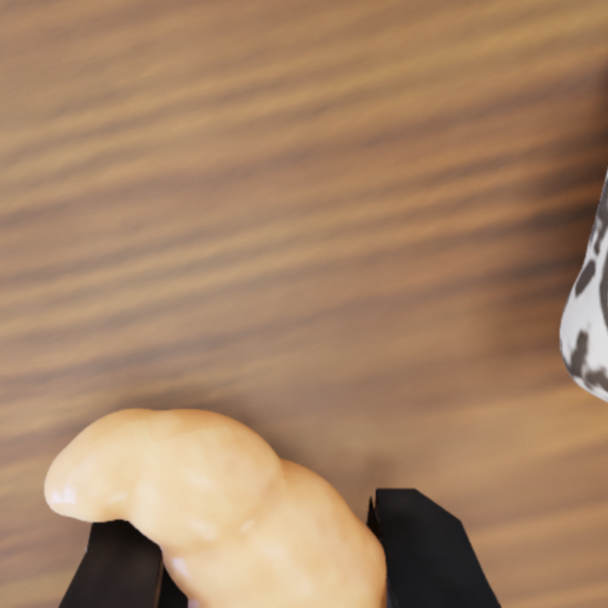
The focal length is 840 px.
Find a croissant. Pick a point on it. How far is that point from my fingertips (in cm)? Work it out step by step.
Where the fingertips would meet: at (276, 542), depth: about 13.8 cm
Croissant: at (239, 510), depth: about 11.0 cm
Ahead = object depth - fingertip depth = 11.0 - 13.8 = -2.8 cm
Right of the fingertips: about -0.5 cm
Down from the fingertips: about -1.3 cm
Distance = sqrt(ahead^2 + right^2 + down^2) = sqrt((-2.8)^2 + (-0.5)^2 + (-1.3)^2) = 3.1 cm
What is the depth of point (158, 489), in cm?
10.9
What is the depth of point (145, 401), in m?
0.14
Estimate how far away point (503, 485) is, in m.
0.15
